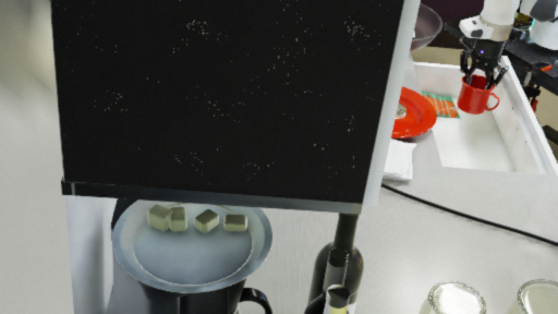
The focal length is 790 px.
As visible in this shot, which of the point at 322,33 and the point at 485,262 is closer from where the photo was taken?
the point at 322,33

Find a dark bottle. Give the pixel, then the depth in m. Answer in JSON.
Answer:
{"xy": [338, 303], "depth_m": 1.064}

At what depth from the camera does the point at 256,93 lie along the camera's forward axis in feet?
2.643

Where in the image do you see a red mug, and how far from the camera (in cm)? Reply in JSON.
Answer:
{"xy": [472, 104], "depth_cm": 218.9}

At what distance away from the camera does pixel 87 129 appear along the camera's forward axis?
32.74 inches

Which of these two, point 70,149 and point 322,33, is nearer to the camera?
point 322,33

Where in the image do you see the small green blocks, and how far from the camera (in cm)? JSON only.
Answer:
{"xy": [158, 218], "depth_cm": 107.6}

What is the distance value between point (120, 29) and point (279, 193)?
25.3cm

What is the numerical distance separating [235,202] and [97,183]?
15.4 cm

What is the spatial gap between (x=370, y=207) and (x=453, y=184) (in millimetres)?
230

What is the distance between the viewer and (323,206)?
2.934 ft

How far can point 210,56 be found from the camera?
78.1 cm

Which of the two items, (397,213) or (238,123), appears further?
(397,213)

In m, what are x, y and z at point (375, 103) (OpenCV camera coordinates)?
(0.099, -0.055, 0.812)

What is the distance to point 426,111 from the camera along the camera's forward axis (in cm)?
202.0

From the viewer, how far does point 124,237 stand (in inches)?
41.89

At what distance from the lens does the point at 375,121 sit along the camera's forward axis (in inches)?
32.51

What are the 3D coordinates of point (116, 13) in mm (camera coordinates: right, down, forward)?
(-155, -136, 754)

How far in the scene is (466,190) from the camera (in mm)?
1797

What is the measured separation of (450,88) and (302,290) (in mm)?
1185
